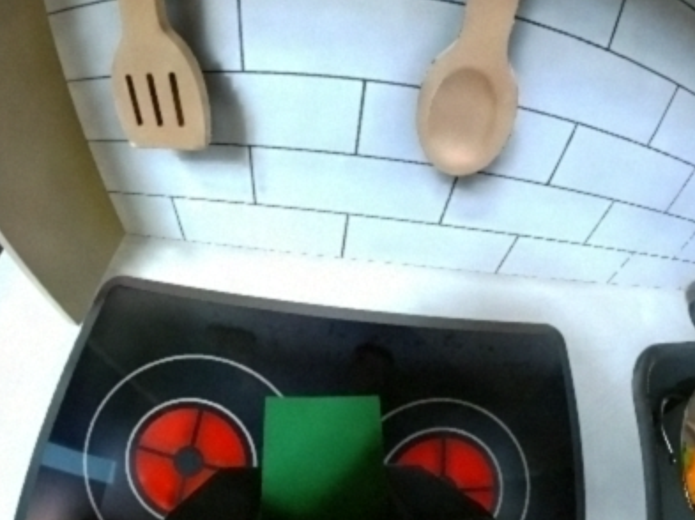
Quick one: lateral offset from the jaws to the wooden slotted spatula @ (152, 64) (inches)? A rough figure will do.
left by 2 inches

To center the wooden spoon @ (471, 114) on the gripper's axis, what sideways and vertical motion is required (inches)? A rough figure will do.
right by 2 inches / up by 5 inches

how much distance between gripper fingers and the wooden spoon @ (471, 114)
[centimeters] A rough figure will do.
13 centimeters

